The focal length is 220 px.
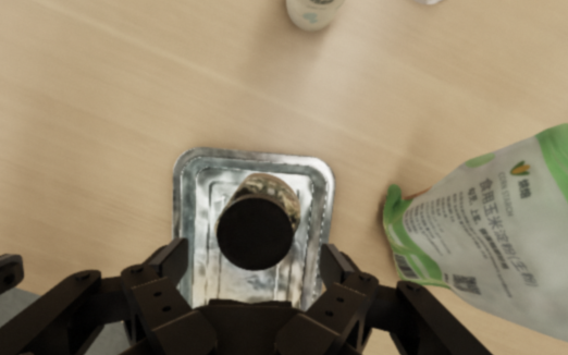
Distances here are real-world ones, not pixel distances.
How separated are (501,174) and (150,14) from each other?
0.351m

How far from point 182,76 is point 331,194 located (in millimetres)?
216

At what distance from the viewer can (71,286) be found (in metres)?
0.076

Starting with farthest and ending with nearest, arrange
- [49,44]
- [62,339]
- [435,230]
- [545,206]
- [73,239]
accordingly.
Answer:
[73,239] → [49,44] → [435,230] → [545,206] → [62,339]

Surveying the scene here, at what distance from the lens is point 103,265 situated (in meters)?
0.266

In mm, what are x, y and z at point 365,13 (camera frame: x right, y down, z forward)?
(87, -177, 263)

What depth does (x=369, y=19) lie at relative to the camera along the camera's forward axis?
26.4 cm

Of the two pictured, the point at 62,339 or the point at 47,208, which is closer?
the point at 62,339

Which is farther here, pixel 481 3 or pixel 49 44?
pixel 481 3

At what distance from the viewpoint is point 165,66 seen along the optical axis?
25.0cm

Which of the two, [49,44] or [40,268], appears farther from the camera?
[40,268]

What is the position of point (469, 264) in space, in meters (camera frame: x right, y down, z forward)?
(0.158, 0.076, 0.201)

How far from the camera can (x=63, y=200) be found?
254 mm

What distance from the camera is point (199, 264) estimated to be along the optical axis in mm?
274

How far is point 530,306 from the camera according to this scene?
171 millimetres

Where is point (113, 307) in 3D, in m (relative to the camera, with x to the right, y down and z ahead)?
(-0.070, 0.053, 0.083)

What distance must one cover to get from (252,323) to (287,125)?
0.227 m

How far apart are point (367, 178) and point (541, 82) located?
0.733ft

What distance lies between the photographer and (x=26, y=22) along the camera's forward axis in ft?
0.766

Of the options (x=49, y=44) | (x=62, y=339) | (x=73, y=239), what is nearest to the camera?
(x=62, y=339)

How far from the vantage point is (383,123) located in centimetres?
27.8

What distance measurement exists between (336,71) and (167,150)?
217 mm

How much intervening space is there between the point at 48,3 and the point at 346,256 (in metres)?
0.385
